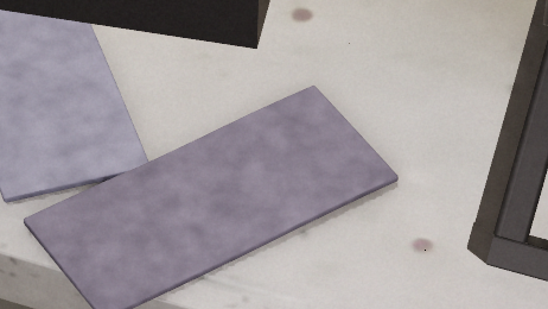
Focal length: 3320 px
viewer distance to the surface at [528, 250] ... 74.0 cm
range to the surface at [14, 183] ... 101.8 cm
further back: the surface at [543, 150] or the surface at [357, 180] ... the surface at [357, 180]
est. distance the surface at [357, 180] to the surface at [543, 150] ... 28.5 cm
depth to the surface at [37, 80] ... 104.8 cm
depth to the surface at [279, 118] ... 103.9 cm
